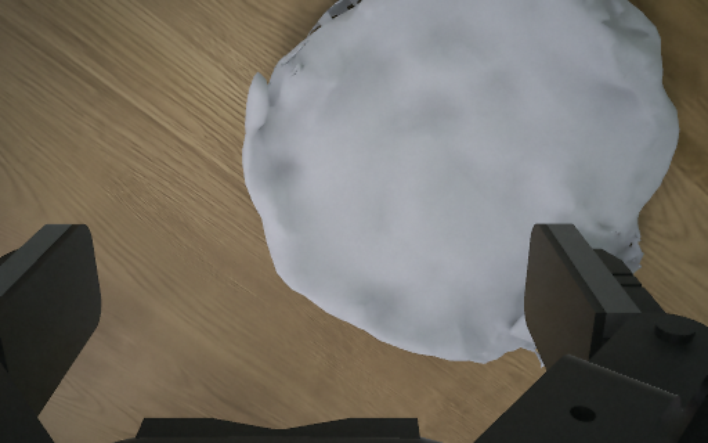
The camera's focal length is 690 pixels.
the spot at pixel (414,431) depth from viewpoint: 3.0 inches
range the spot at pixel (622,186) to the spot at pixel (520,399): 17.8 inches
the spot at pixel (444,152) camera range: 18.8 inches
the spot at pixel (155,8) distance to camera: 18.6 inches
the spot at pixel (622,186) to the spot at pixel (520,399) depth separation: 16.4 inches
